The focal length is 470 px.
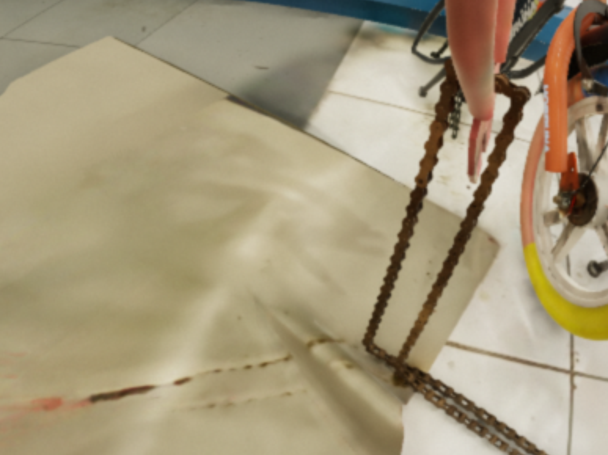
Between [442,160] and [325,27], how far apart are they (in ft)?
1.51

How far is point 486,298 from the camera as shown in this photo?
1.611 ft

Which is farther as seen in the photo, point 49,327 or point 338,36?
point 338,36

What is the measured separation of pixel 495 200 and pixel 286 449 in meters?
0.42

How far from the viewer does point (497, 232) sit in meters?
0.56

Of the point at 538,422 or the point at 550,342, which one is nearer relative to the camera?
the point at 538,422

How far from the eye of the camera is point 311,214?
55.6 cm

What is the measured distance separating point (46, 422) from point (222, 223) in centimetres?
29.4

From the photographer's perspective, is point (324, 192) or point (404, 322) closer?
point (404, 322)

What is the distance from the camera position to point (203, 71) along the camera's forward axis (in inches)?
30.63

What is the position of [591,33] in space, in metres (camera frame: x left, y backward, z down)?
(-0.274, -0.353, -0.175)

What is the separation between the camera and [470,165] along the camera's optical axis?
0.24m

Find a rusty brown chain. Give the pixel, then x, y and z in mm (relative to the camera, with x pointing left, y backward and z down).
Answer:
(409, 372), at (-101, -422, 139)

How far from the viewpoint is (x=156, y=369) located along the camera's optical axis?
0.41 metres

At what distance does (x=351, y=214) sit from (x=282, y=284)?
137mm

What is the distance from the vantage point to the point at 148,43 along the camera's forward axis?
85.2cm

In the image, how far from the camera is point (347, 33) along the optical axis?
2.991 ft

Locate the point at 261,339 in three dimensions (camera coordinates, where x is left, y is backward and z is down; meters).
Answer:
(0.040, -0.441, 0.109)

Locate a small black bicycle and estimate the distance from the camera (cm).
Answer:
[582,61], 35.5 cm
